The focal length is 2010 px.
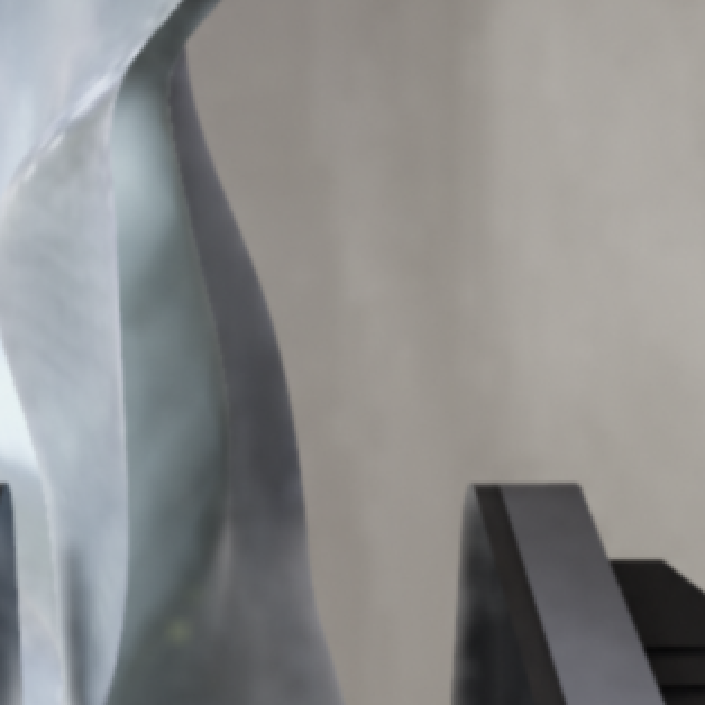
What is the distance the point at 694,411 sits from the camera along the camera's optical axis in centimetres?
19.2

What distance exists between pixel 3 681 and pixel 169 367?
2.3cm

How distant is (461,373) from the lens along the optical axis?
0.23 m

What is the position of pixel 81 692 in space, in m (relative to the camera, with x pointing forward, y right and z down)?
(0.121, -0.017, 0.021)

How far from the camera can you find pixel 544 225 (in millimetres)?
209

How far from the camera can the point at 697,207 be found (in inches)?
7.26

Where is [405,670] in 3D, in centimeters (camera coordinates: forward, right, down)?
(26.7, 0.7, 4.2)

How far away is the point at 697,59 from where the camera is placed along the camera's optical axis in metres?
0.18

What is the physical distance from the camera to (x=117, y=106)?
11.8cm

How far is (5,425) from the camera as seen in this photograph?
7.25 inches

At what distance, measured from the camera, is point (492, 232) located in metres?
0.22

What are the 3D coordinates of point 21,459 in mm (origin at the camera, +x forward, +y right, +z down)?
(183, -30, 10)

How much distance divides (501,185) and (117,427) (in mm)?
105

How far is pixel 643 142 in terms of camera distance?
190 millimetres

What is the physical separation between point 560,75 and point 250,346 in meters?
0.05
